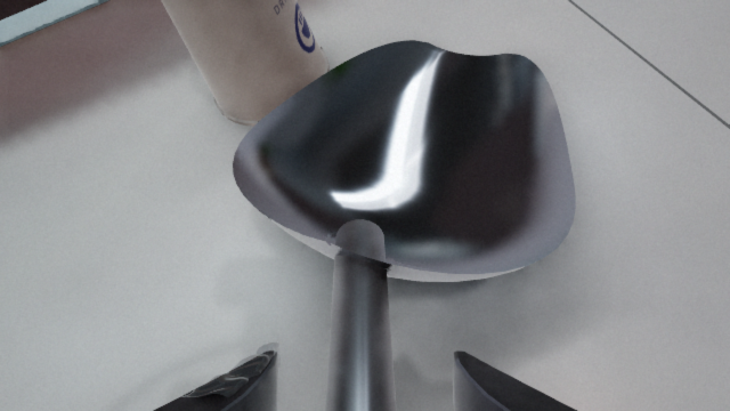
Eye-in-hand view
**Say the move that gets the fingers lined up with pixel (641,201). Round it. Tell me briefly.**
Move 5 inches right and 1 inch up to align with pixel (641,201).

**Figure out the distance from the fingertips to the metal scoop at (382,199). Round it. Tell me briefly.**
Approximately 4 inches.

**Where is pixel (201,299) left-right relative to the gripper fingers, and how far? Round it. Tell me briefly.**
3 inches left.

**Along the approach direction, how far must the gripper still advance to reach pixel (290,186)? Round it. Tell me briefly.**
Close to 3 inches.

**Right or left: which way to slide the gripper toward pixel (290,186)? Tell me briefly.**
Looks like left.

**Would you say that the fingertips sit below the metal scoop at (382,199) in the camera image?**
Yes.

